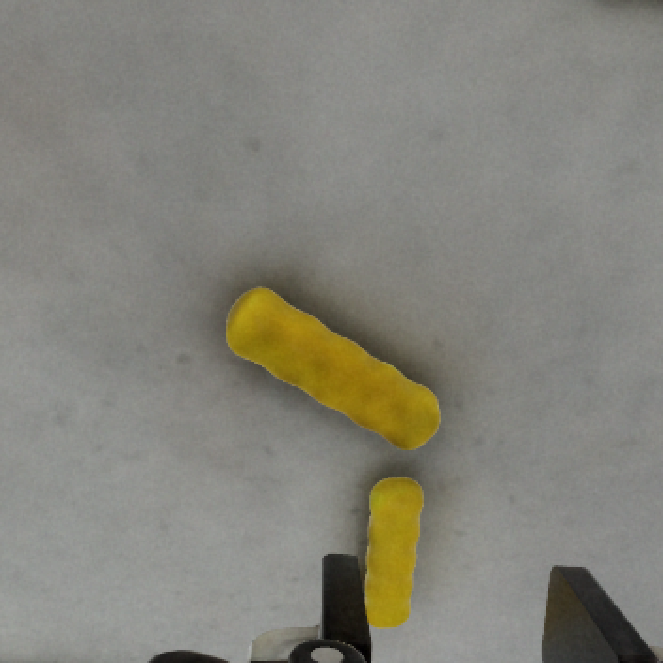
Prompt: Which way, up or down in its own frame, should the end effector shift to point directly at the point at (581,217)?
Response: up

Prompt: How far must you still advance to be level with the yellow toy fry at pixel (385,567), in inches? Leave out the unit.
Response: 1.7

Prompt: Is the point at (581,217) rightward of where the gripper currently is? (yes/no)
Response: yes

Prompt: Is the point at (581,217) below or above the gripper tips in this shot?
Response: above

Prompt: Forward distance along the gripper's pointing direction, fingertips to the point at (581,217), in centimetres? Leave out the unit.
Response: 1.0

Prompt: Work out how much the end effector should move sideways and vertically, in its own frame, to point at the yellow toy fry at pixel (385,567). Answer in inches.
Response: 0.3 left, 0.5 down

